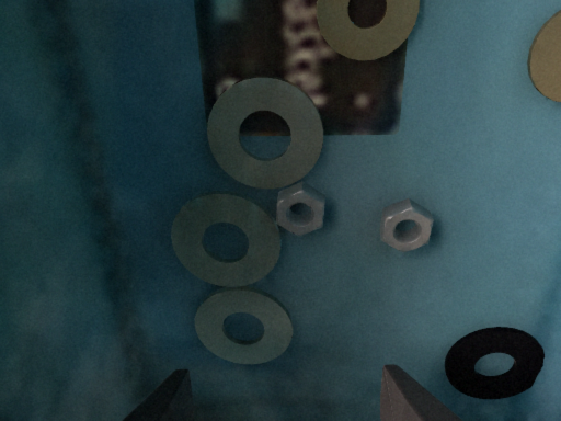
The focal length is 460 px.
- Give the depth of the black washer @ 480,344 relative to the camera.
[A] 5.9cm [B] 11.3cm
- B
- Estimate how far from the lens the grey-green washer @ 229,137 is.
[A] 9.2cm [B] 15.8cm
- A
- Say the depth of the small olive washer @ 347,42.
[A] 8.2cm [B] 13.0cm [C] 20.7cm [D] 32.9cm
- A
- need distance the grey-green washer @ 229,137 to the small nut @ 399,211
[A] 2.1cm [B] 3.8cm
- B
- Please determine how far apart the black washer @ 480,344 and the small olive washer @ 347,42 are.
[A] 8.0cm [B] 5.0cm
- A
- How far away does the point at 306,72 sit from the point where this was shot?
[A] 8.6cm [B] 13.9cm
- A
